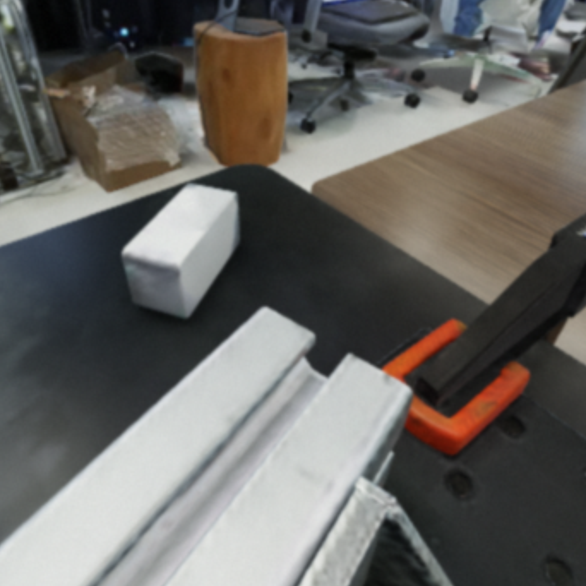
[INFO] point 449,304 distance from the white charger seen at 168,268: 10.9 centimeters
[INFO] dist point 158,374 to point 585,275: 14.1 centimeters
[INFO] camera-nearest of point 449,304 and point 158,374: Point 158,374
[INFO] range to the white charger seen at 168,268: 16.1 centimeters
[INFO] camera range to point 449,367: 13.1 centimeters
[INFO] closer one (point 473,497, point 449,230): Point 473,497
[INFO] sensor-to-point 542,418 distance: 13.9 centimeters
